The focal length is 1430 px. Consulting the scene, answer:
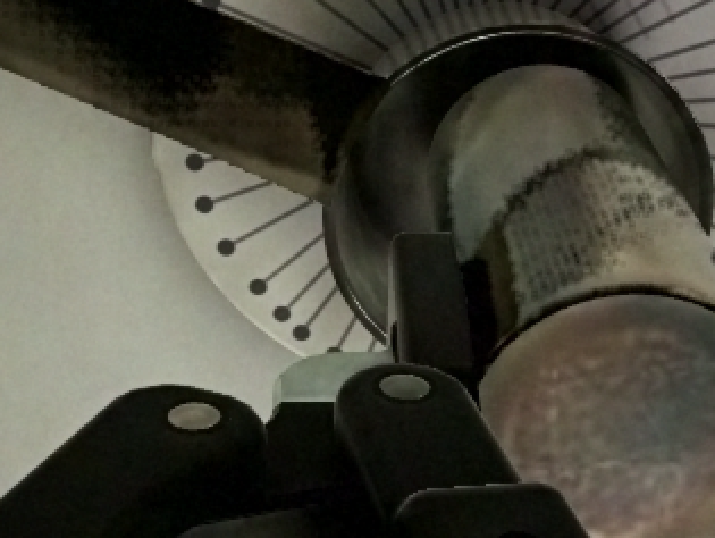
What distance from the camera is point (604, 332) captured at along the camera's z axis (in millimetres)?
138

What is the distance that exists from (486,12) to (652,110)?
2.9cm

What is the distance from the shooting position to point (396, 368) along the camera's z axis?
12.6cm

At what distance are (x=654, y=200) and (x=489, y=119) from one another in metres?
0.040

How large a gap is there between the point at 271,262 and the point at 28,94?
48 millimetres

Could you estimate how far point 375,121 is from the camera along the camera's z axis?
226 millimetres

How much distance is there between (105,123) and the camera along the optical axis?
0.235 m

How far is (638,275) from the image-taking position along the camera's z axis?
0.453ft

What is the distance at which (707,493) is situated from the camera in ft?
0.475

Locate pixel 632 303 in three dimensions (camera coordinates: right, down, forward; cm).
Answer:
(2.6, 0.3, 13.7)

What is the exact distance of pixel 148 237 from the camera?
24.3 centimetres

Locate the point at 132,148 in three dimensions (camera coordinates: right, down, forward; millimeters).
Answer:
(-37, -20, 237)

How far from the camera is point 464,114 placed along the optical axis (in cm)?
20.5

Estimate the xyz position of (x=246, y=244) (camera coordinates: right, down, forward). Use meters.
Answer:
(-0.018, -0.004, 0.234)

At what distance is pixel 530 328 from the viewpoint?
138 mm

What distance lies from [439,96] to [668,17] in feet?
0.120
